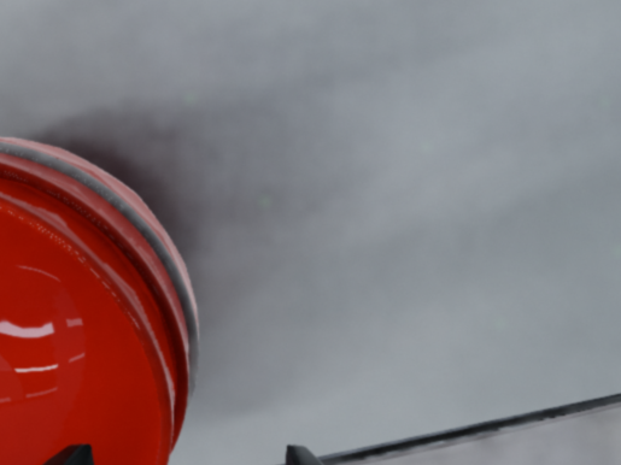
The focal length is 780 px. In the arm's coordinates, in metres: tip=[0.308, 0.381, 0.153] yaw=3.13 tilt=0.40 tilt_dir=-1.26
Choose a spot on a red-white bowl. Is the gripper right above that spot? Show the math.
Red-white bowl: pixel (82, 168)
Where the gripper would land: (250, 209)
Gap right in the picture ~ -0.037 m
Gap up in the picture ~ 0.029 m
Picture right, in the arm's axes = (cos(yaw), sin(yaw)) = (cos(3.13), sin(3.13)) = (-1.000, 0.012)
Picture up, in the arm's axes = (-sin(yaw), cos(yaw)) = (-0.012, -1.000)
Move = gap right * picture right + gap up * picture up = -0.037 * (-1.000, 0.012) + 0.029 * (-0.012, -1.000) = (0.037, -0.029) m
Target = tip + move = (0.308, 0.381) + (0.037, -0.029) = (0.345, 0.352) m
Distance to move = sqrt(0.037**2 + (-0.029)**2) = 0.047 m
Lined up (within 0.02 m)? 0.047 >= 0.02, so no
